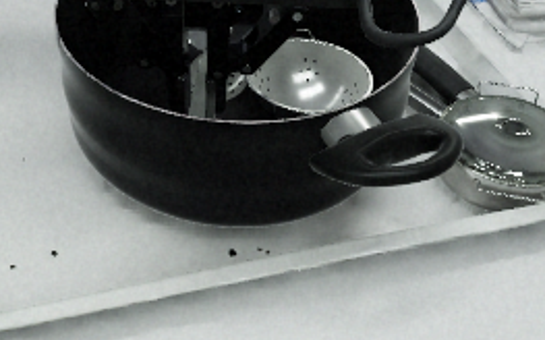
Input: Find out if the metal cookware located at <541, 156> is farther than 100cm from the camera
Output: no
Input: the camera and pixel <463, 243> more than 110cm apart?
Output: no
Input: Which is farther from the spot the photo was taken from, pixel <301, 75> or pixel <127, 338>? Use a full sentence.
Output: Of pixel <301, 75> and pixel <127, 338>, the one sitting further away is pixel <301, 75>.
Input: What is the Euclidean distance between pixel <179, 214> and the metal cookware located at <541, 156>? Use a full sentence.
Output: distance from pixel <179, 214> to the metal cookware located at <541, 156> is roughly 24.1cm
